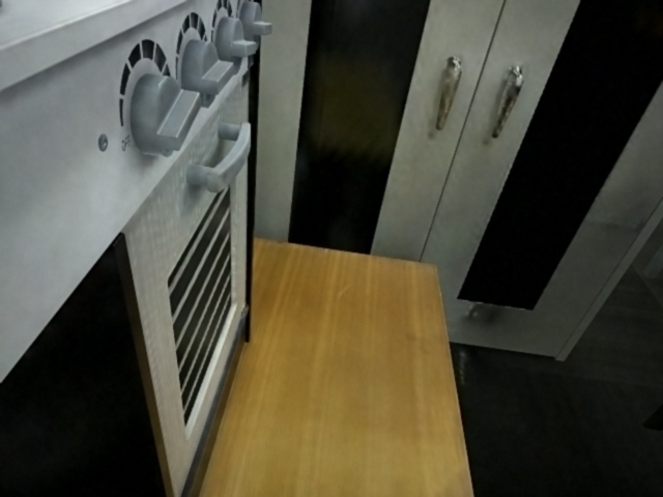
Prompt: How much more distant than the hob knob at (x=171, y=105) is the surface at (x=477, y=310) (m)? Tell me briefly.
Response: Something like 0.912 m.

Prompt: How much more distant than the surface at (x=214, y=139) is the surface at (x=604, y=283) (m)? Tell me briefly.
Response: Something like 0.687 m.

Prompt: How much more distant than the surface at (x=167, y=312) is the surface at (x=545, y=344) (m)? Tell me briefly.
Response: Something like 0.873 m.

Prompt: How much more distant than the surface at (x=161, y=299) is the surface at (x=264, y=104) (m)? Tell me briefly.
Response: Something like 0.557 m.

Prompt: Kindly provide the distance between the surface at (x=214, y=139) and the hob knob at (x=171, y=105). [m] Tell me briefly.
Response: 0.151 m

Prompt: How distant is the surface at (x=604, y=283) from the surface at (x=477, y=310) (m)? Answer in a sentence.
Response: The distance is about 0.291 m.

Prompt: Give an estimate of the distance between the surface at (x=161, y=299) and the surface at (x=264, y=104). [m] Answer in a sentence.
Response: It's about 0.635 m.

